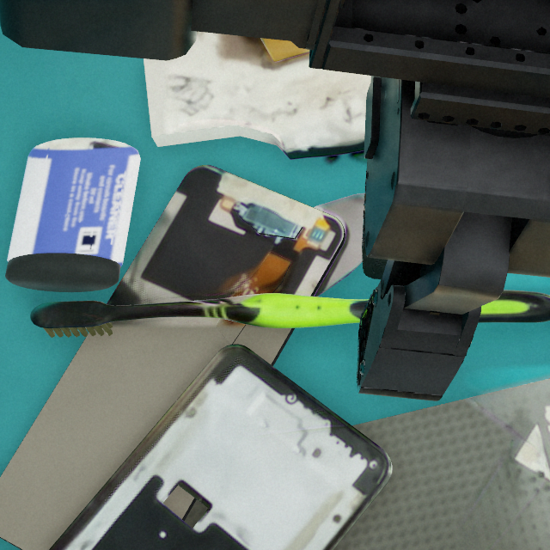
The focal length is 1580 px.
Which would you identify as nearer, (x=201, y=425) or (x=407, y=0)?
(x=407, y=0)

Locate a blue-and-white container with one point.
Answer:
(70, 208)

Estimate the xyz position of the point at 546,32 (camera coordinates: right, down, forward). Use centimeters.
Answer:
(6.6, -5.9, 38.5)

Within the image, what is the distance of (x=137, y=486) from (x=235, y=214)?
109 millimetres

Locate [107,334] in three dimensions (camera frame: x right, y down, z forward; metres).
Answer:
(-0.061, 0.022, 0.580)

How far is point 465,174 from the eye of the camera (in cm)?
39.3

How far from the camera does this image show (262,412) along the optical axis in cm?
55.0

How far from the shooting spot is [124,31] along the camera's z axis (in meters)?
0.36

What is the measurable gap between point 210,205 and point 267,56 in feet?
0.21

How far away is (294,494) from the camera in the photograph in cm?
53.6

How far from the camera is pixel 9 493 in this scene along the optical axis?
0.56m

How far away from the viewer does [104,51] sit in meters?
0.37

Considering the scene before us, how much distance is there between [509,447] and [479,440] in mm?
10

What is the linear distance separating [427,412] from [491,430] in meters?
0.02

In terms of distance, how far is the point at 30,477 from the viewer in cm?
56.4

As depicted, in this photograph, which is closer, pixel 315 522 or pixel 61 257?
pixel 315 522

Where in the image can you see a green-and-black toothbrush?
(253, 307)

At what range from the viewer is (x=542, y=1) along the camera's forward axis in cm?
38.8

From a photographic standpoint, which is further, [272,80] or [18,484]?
[272,80]
